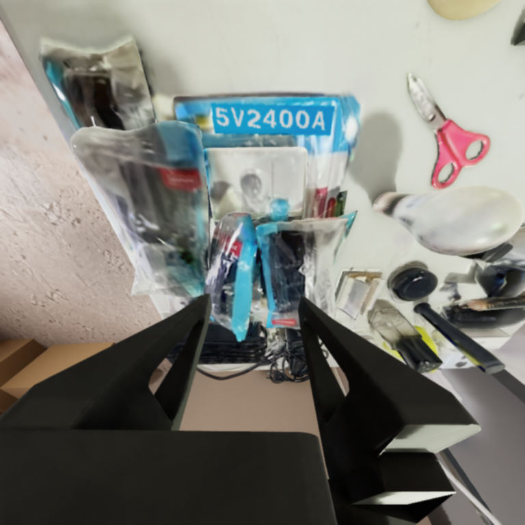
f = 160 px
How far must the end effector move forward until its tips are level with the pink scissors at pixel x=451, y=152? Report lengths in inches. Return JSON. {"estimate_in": 4.8}
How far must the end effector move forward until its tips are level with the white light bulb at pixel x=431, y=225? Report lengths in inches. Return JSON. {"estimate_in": 1.3}
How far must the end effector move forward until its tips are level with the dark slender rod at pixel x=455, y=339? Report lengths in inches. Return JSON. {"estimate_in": 2.3}
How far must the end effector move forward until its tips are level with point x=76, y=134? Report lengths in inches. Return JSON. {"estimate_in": 2.2}
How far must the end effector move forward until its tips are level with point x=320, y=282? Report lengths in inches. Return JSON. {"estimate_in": 1.9}
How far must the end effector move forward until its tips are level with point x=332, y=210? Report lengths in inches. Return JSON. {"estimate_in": 4.9}
